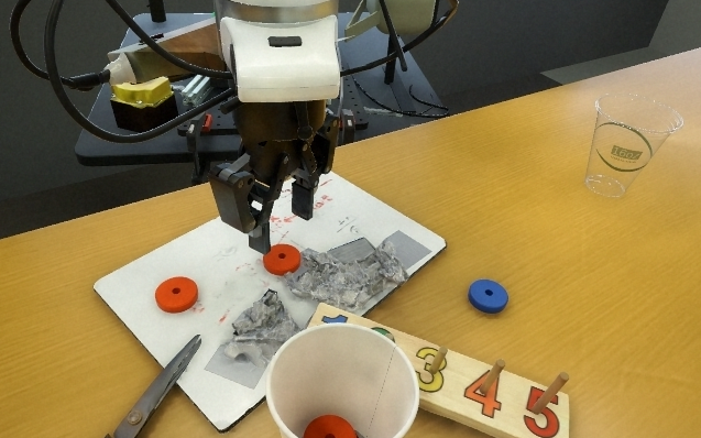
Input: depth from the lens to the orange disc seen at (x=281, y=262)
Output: 50.2 centimeters, roughly.
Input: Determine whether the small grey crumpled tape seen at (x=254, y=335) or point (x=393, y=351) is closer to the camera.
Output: It looks like point (x=393, y=351) is nearer.
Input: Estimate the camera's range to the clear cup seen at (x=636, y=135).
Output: Somewhere near 58.7 centimeters.
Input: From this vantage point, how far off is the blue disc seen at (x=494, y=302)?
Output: Around 49.4 centimeters.
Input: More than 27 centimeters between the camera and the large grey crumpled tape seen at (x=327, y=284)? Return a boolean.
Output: True
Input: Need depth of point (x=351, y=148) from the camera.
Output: About 70.9 centimeters.
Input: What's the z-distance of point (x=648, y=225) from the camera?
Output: 62.1 centimeters.
